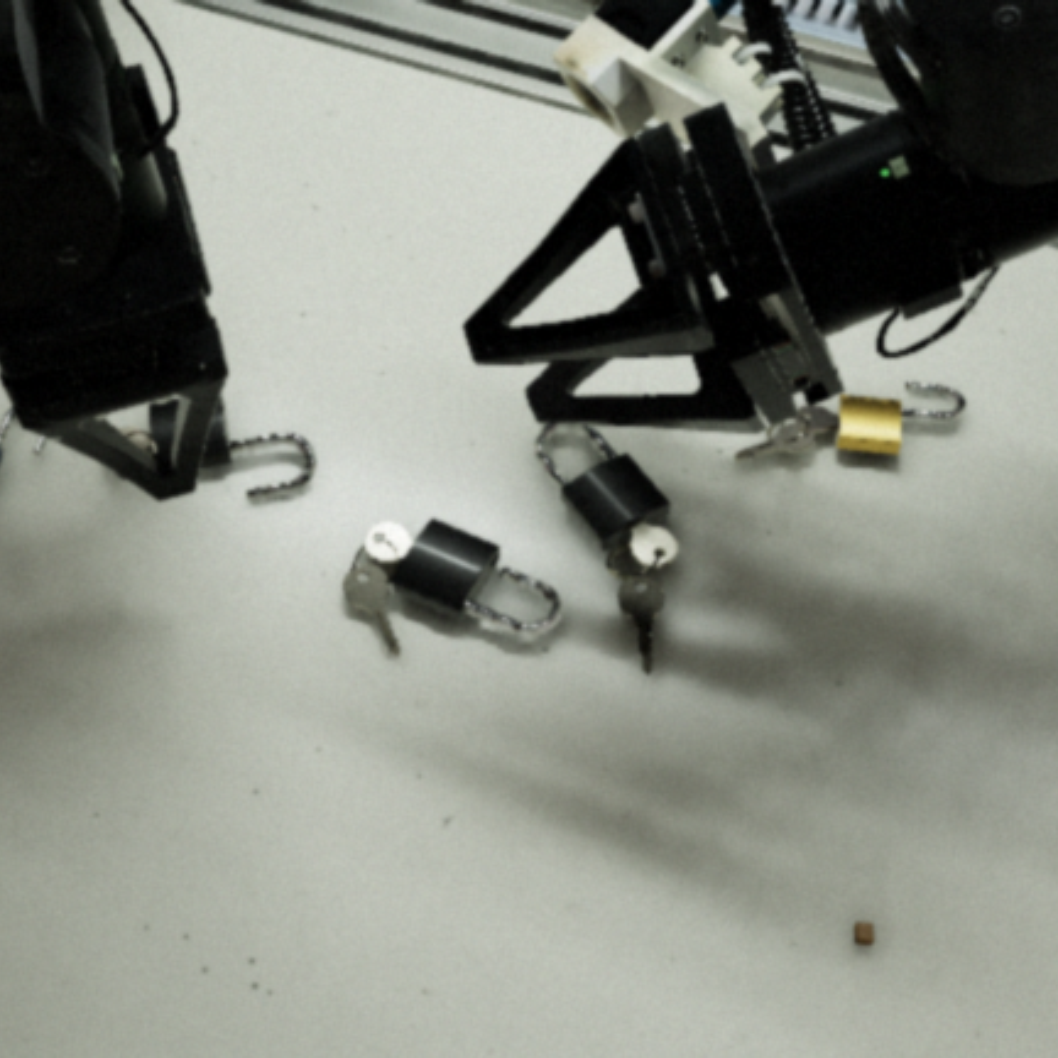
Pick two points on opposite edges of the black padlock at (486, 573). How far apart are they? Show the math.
Physical size ≈ 2.9 cm
Edges: (469, 614), (498, 546)
Size in the image = sqrt((498 - 469)^2 + (614 - 546)^2) = 74 px
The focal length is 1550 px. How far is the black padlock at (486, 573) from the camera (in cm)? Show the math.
Distance from the camera = focal length * physical size / size in the image = 1550 * 2.9 / 74 = 60.7 cm
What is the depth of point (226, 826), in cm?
53.2
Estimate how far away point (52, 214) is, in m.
0.370
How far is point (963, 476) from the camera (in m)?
0.607
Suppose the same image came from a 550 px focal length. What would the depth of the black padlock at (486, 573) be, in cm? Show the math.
Distance from the camera = focal length * physical size / size in the image = 550 * 2.9 / 74 = 21.6 cm
